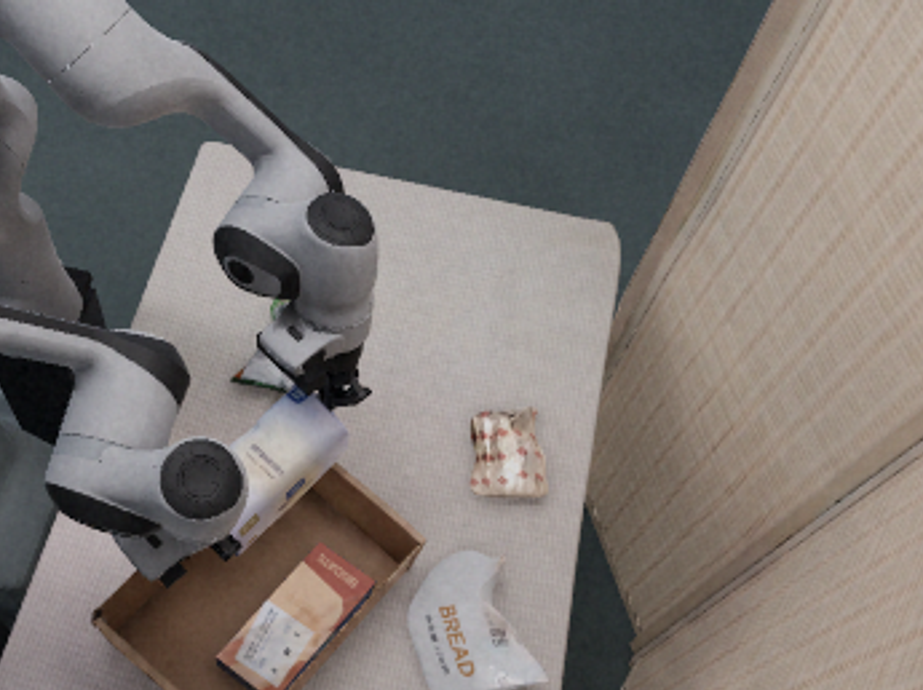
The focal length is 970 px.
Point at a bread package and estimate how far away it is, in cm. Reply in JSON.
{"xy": [450, 600], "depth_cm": 131.9}
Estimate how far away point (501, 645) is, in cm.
126.2
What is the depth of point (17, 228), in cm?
126.0
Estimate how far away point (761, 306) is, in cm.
141.2
